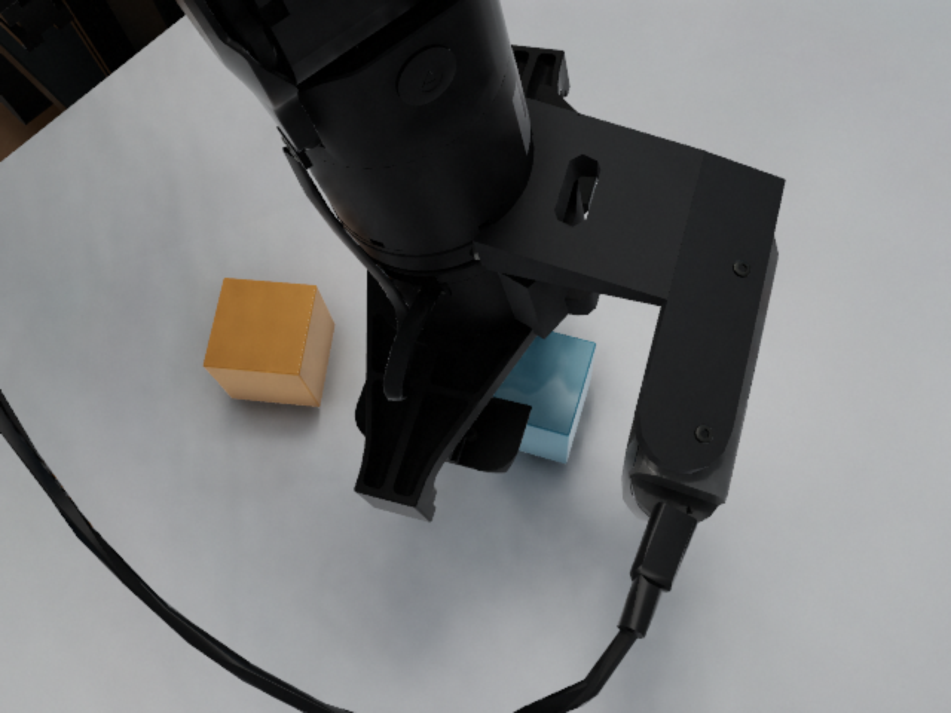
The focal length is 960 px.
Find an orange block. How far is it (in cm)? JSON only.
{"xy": [266, 355], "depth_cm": 38.5}
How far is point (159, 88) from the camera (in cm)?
48.8
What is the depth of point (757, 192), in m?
0.254
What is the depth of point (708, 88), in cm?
46.7
